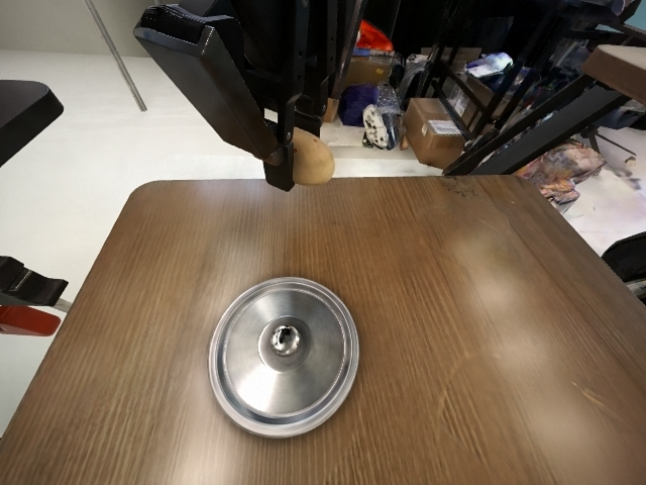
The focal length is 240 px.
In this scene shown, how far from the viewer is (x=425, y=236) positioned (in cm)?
22.9

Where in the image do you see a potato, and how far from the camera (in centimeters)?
(313, 166), 15.7 centimeters

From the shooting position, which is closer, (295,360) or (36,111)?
(295,360)

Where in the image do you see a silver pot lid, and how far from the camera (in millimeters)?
[299, 346], 160 millimeters

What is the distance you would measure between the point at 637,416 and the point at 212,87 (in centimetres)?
29.8

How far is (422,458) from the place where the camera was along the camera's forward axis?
134mm

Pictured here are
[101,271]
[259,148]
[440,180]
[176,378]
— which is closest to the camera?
[259,148]

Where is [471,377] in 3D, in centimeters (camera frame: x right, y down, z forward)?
(9.9, 9.0, 16.0)

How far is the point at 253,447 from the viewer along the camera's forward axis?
0.132 meters

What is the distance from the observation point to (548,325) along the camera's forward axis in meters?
0.184

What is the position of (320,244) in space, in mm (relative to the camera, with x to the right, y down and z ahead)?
(-2, 1, 216)

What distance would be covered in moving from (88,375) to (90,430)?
31 millimetres

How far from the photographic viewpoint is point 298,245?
0.214 meters

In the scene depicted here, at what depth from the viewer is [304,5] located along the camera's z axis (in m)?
0.098

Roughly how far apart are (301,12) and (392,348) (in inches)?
7.48

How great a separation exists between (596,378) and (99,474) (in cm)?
30.4

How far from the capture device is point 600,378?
0.164 metres

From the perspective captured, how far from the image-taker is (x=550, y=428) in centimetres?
14.6

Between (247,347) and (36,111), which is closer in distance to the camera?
(247,347)
